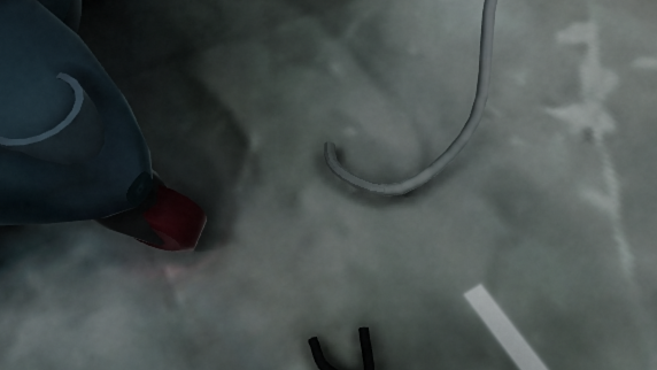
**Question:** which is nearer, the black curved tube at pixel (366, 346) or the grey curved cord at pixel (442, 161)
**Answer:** the black curved tube

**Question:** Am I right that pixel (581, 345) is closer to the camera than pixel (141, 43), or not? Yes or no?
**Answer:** yes

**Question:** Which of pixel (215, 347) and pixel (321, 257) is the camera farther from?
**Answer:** pixel (321, 257)

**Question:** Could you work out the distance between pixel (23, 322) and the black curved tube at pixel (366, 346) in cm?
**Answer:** approx. 16.1 cm

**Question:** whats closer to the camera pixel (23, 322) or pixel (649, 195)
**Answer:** pixel (23, 322)

